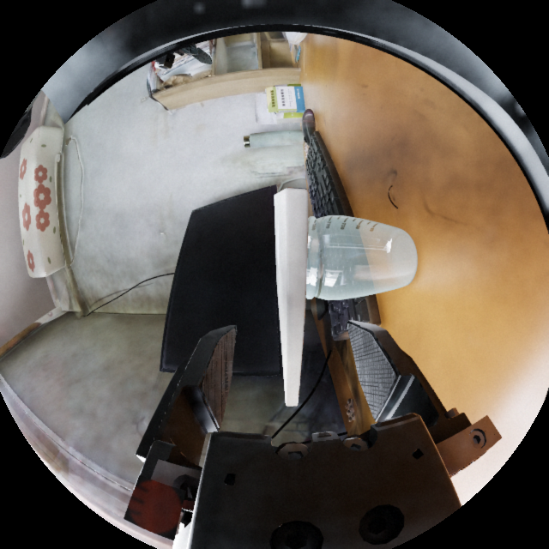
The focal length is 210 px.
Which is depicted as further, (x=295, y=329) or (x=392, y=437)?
(x=295, y=329)

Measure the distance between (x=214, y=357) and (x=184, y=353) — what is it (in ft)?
1.347

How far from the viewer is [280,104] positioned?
47.4 cm

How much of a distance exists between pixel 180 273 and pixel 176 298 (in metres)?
0.079

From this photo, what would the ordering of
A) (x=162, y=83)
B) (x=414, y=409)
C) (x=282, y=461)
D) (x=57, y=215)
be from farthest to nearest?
1. (x=57, y=215)
2. (x=162, y=83)
3. (x=414, y=409)
4. (x=282, y=461)

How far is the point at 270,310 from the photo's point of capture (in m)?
0.404

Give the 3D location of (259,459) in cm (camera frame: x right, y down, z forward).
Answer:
(-0.2, 2.5, 2.0)

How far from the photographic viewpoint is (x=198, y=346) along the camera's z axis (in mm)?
69

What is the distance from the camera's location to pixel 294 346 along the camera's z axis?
0.260 ft

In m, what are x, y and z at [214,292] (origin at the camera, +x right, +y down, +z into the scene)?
(-0.139, 0.043, 0.463)

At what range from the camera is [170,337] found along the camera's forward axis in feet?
1.432

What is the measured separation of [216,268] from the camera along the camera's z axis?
499mm

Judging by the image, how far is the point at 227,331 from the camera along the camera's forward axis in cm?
8.9

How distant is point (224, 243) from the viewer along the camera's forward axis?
0.535 m

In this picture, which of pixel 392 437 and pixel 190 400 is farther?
pixel 190 400

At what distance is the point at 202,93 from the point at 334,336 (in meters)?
0.851

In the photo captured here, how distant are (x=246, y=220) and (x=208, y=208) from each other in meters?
0.183

